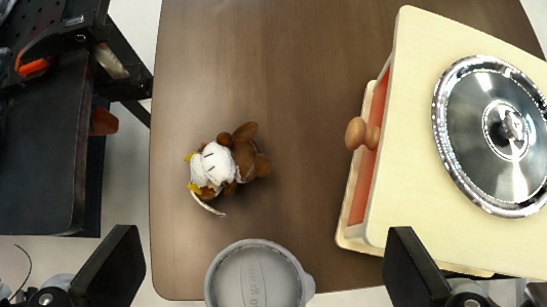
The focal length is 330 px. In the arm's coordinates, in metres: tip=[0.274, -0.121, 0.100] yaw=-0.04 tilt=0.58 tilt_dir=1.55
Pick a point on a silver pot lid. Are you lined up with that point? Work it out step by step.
Silver pot lid: at (495, 146)
Spot straight below the gripper: (274, 237)
Gap right in the picture ≈ 0.122 m
Gap up in the picture ≈ 0.043 m
Picture right, in the arm's axes = (cos(yaw), sin(yaw)) = (cos(-0.04), sin(-0.04)) = (0.999, -0.040)
Picture up, in the arm's axes = (-sin(yaw), cos(yaw)) = (0.040, 0.999)
Move = gap right × picture right + gap up × picture up = 0.122 × (0.999, -0.040) + 0.043 × (0.040, 0.999) = (0.124, 0.038) m
New position = tip + move = (0.274, -0.121) + (0.124, 0.038) = (0.398, -0.083) m
Distance to move = √(0.124² + 0.038²) = 0.130 m
Lined up (within 0.02 m)? 0.130 ≥ 0.02, so no
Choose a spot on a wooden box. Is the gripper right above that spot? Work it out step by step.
Wooden box: at (407, 152)
Spot straight below the gripper: (274, 237)
Gap right in the picture ≈ 0.070 m
Gap up in the picture ≈ 0.039 m
Picture right, in the arm's axes = (cos(yaw), sin(yaw)) = (cos(-0.04), sin(-0.04)) = (0.999, -0.040)
Picture up, in the arm's axes = (-sin(yaw), cos(yaw)) = (0.040, 0.999)
Move = gap right × picture right + gap up × picture up = 0.070 × (0.999, -0.040) + 0.039 × (0.040, 0.999) = (0.071, 0.036) m
New position = tip + move = (0.274, -0.121) + (0.071, 0.036) = (0.345, -0.085) m
Distance to move = √(0.071² + 0.036²) = 0.080 m
Lined up (within 0.02 m)? 0.080 ≥ 0.02, so no
